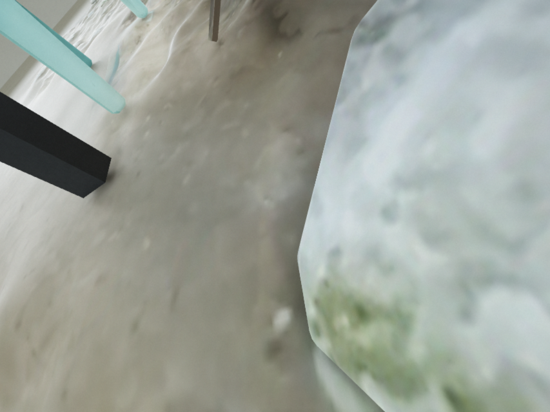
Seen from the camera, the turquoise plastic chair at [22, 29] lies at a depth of 32 centimetres.
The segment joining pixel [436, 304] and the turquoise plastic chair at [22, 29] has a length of 51 centimetres.
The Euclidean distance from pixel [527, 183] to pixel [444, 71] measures 4 centimetres.
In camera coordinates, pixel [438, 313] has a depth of 8 centimetres.
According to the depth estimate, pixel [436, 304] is 8 centimetres from the camera.
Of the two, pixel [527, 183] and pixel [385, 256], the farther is pixel [385, 256].
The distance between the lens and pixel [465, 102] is 8 centimetres.
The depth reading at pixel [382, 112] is 10 centimetres.
